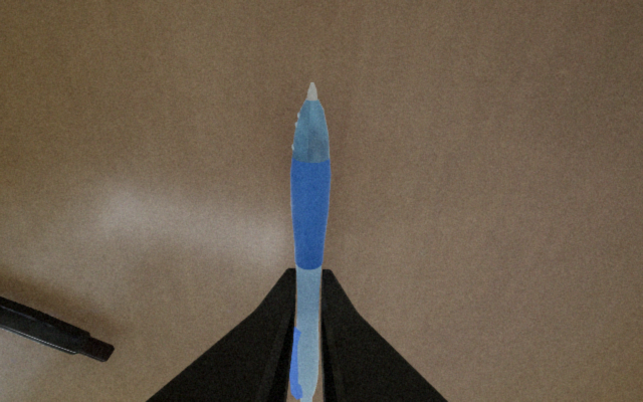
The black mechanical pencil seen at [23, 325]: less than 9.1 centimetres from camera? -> no
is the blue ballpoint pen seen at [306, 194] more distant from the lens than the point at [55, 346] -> no
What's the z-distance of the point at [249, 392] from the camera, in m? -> 0.051 metres
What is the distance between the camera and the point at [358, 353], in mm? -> 63 millimetres
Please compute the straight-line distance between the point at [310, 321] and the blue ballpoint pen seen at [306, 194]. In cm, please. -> 5.3 centimetres
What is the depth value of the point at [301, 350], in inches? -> 4.8 inches
